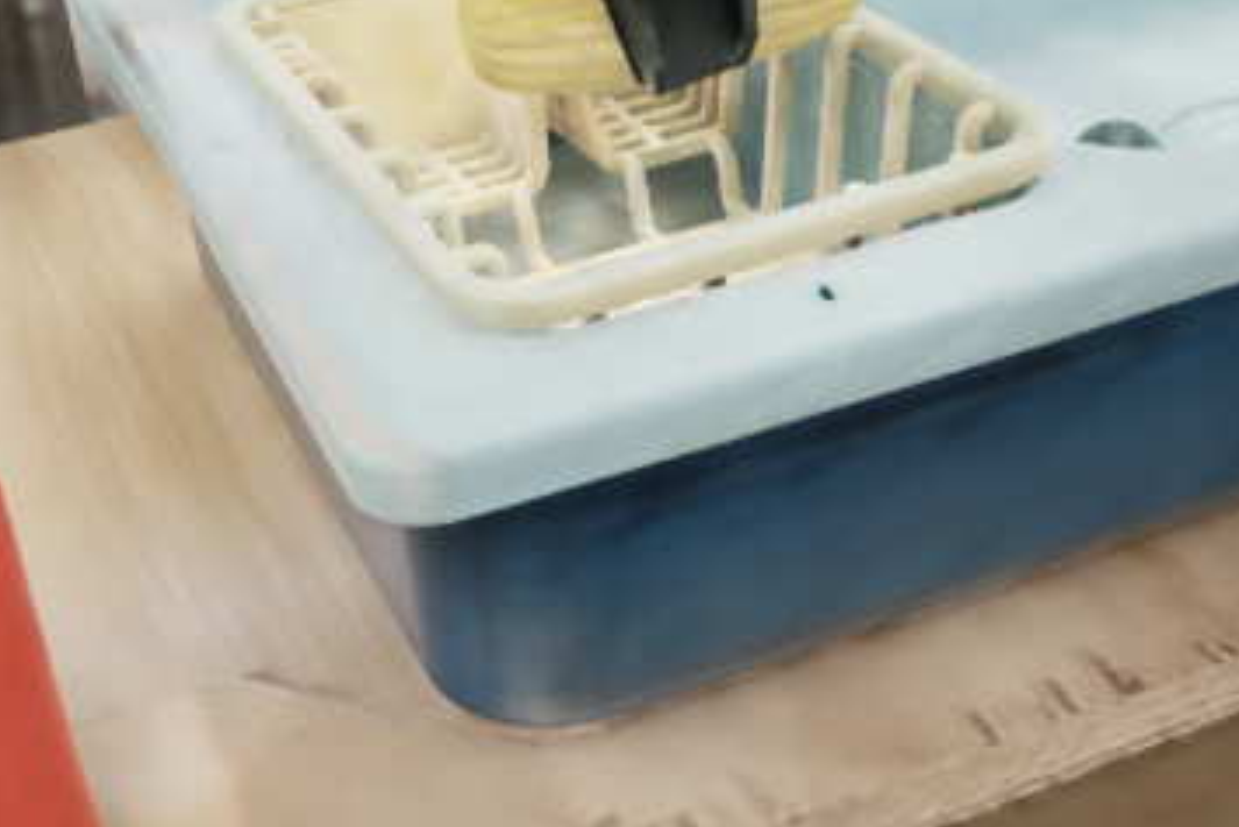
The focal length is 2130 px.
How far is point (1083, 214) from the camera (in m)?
0.393
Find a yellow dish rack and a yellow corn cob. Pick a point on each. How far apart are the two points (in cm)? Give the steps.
Yellow dish rack: at (322, 33), depth: about 51.1 cm
Yellow corn cob: at (525, 19), depth: about 41.6 cm
Difference across the image: about 4.9 cm
Depth difference = 51.1 - 41.6 = 9.5 cm
Total distance = sqrt(difference across the image^2 + depth difference^2) = sqrt(4.9^2 + 9.5^2) = 10.7 cm
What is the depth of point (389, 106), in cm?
52.0
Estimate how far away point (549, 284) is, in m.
0.373
